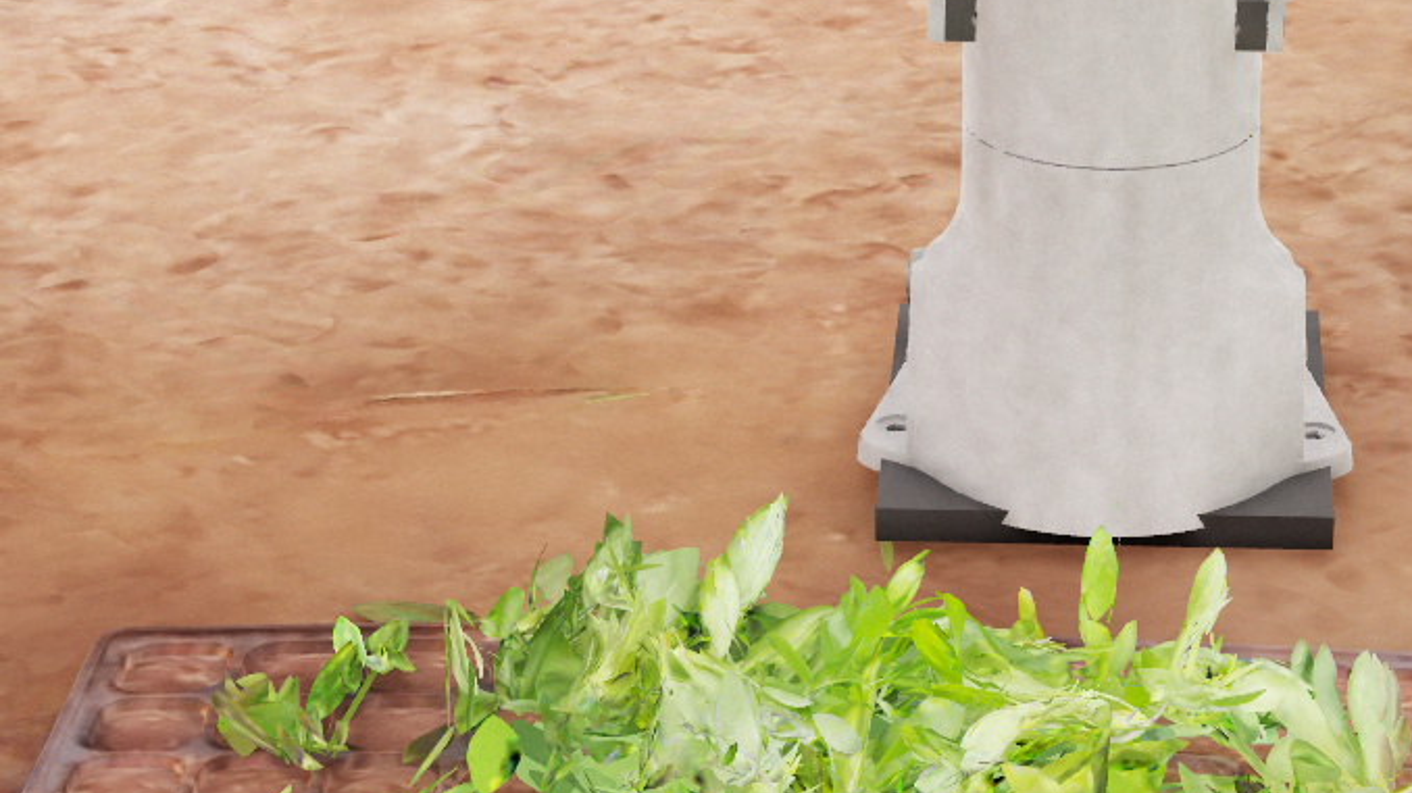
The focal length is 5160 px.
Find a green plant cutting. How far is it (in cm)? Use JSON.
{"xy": [236, 717], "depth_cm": 168.9}
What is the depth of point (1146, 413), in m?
1.902
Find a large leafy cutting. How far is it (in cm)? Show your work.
Position in the image: (690, 723)
Edges: (654, 704), (849, 759)
Apparent size = √((849 − 654)² + (759 − 704)²) = 203 px
True size ≈ 6.1 cm
Distance = focal length × true size ÷ apparent size = 5160 × 6.1 ÷ 203 = 155.1 cm
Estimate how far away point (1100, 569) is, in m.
1.610
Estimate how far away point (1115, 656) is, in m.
1.610
